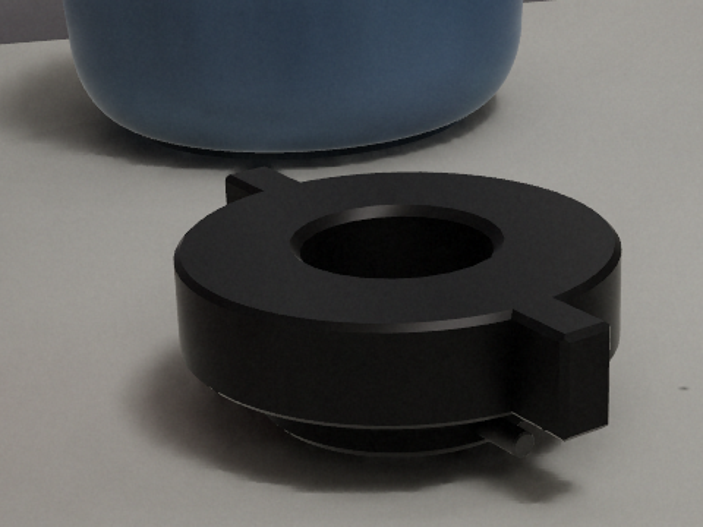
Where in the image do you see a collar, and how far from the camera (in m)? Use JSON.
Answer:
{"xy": [504, 278], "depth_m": 0.278}

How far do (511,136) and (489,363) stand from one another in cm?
17.3

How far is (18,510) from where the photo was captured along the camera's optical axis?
10.83 inches

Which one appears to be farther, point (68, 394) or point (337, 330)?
point (68, 394)

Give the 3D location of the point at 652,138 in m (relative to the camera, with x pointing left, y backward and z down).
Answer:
(-0.067, -0.428, -0.028)

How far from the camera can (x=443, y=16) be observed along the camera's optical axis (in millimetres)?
410

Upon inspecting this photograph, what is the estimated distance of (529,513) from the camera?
0.879ft

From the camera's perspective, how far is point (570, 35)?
51.7 centimetres

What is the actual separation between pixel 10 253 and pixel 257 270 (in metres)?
0.105

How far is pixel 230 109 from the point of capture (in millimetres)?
409

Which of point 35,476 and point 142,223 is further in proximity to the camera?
point 142,223

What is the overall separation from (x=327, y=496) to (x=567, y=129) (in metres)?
0.182

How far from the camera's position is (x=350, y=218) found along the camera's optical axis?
307 mm

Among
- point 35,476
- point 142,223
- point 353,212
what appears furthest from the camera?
point 142,223

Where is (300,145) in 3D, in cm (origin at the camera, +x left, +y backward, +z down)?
(1.1, -41.5, -2.5)

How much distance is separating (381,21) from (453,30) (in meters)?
0.019

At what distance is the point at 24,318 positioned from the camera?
1.127 feet

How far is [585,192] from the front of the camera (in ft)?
1.297
